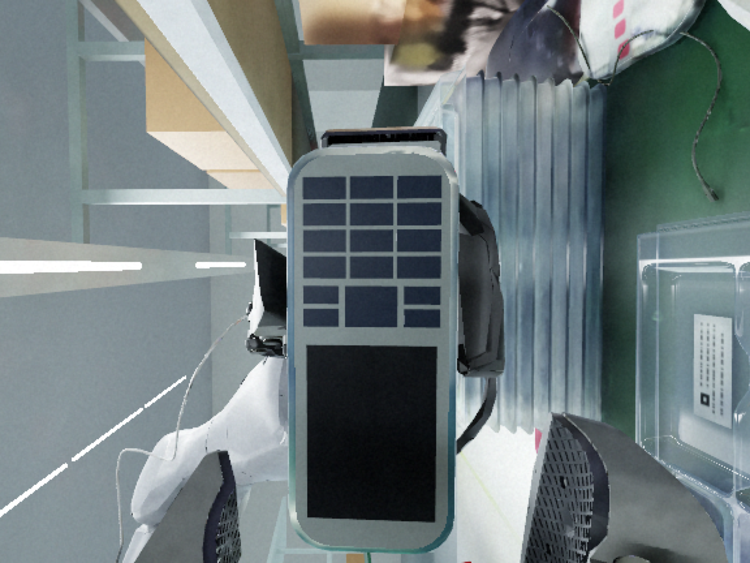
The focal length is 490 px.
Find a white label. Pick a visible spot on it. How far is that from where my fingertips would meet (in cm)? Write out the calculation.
Where the fingertips would meet: pixel (379, 454), depth ~ 13.1 cm
White label: pixel (715, 361), depth ~ 33.0 cm
Ahead = object depth - fingertip depth = 33.0 - 13.1 = 19.9 cm
Right of the fingertips ~ 24.0 cm
Down from the fingertips ~ 0.8 cm
Total distance = sqrt(ahead**2 + right**2 + down**2) = sqrt(19.9**2 + 24.0**2 + 0.8**2) = 31.2 cm
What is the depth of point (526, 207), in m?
0.471
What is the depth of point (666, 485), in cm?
8.3
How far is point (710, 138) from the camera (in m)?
0.338
